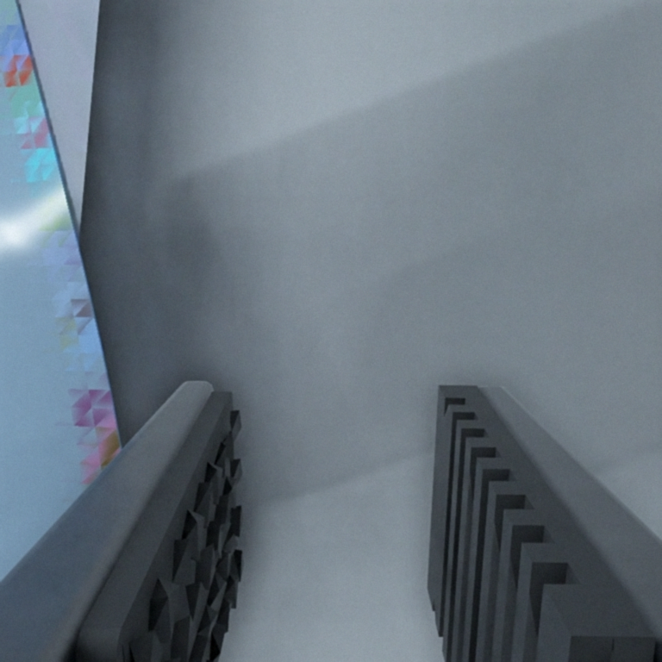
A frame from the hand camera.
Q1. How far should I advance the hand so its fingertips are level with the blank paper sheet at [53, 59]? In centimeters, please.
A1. 1.9 centimetres

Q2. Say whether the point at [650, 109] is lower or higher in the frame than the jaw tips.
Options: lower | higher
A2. higher

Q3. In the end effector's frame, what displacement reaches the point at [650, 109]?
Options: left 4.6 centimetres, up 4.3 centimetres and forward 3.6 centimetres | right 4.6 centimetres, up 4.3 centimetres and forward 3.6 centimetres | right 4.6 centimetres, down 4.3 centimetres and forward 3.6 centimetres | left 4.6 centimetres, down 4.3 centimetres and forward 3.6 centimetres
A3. right 4.6 centimetres, up 4.3 centimetres and forward 3.6 centimetres

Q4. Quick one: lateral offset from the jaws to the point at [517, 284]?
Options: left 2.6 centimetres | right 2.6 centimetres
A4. right 2.6 centimetres

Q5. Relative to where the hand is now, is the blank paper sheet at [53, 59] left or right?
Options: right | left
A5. left

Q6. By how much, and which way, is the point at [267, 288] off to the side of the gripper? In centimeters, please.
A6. Left 1.0 centimetres

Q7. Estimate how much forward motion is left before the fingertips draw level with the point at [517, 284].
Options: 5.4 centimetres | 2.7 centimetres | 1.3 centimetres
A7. 2.7 centimetres

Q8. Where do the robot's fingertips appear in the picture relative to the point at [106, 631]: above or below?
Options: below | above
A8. above

